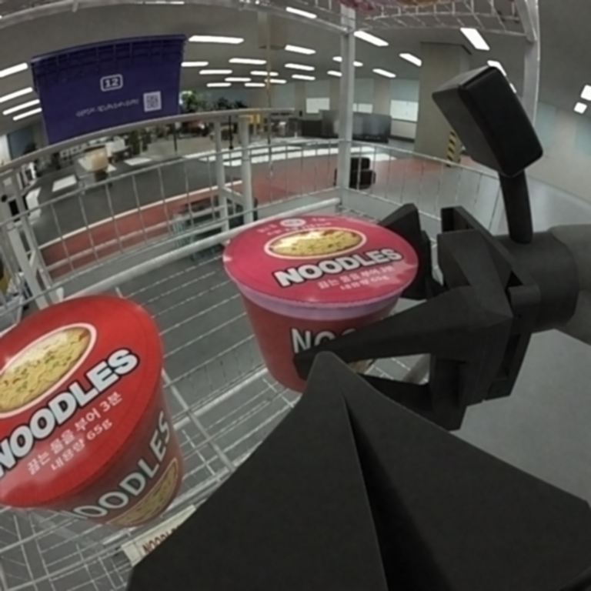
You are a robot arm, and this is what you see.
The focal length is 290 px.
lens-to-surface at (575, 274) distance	96 mm
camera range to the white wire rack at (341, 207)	426 mm
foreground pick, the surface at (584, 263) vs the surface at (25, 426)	the surface at (25, 426)
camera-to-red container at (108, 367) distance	75 mm
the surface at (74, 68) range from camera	540 mm
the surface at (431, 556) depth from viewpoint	15 mm
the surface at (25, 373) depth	68 mm
